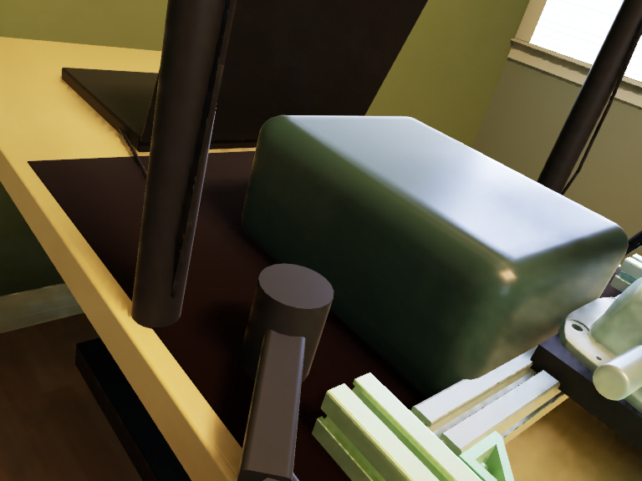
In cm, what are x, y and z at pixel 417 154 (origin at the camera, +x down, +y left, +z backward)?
(-7.5, -8.4, -48.7)

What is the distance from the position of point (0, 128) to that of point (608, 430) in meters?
0.647

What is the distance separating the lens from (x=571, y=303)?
0.429 m

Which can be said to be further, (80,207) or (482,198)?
(80,207)

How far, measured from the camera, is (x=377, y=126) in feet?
1.742

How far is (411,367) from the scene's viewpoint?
1.286 feet

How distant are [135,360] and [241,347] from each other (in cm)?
7.1

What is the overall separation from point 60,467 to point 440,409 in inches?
38.66

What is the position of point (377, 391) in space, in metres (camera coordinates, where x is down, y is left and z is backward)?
(0.091, -0.034, -0.338)

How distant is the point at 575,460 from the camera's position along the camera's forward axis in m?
0.386

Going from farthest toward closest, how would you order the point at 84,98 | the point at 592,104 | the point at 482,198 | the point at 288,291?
the point at 84,98, the point at 592,104, the point at 482,198, the point at 288,291

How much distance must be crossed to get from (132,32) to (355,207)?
0.968 m

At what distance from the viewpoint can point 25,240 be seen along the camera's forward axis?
125.7 cm

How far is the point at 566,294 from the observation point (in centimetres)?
40.6

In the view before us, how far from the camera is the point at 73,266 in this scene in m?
0.447

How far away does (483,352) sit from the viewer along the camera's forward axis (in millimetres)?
360

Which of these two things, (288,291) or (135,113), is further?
(135,113)

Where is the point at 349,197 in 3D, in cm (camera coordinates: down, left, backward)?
(-3.2, -2.1, -41.3)

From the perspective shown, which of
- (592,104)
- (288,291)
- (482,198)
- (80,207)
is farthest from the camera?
(592,104)

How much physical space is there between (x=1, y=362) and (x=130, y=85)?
0.807 metres

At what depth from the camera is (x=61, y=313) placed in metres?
1.407

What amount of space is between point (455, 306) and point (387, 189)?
98 mm

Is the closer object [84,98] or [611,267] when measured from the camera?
[611,267]
